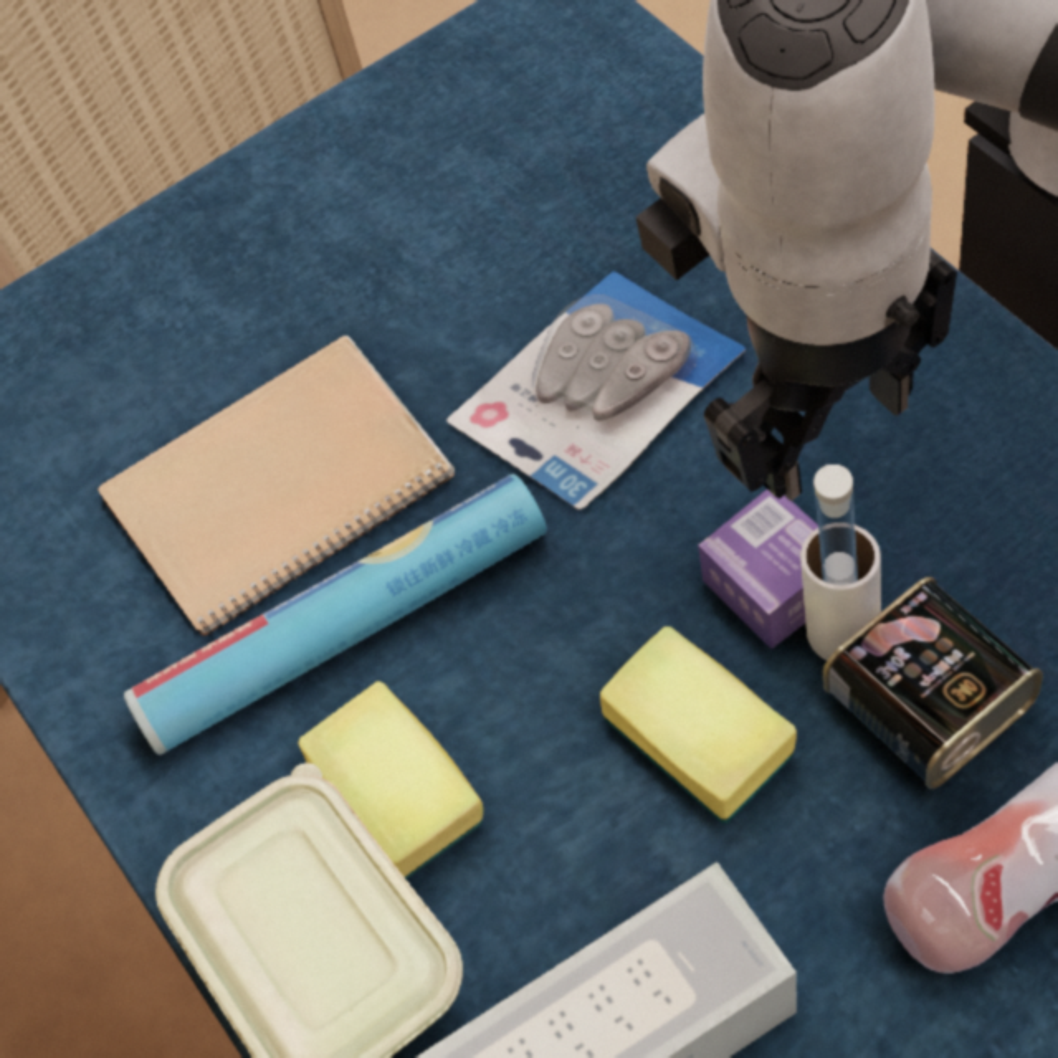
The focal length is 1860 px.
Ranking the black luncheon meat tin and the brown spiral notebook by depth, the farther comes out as the brown spiral notebook.
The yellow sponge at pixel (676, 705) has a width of 0.073 m.
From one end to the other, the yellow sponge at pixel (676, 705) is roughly 0.113 m.
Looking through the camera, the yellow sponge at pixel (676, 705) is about 1.140 m away.
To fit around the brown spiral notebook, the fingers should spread 0.209 m.
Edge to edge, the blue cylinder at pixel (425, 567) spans 0.047 m.
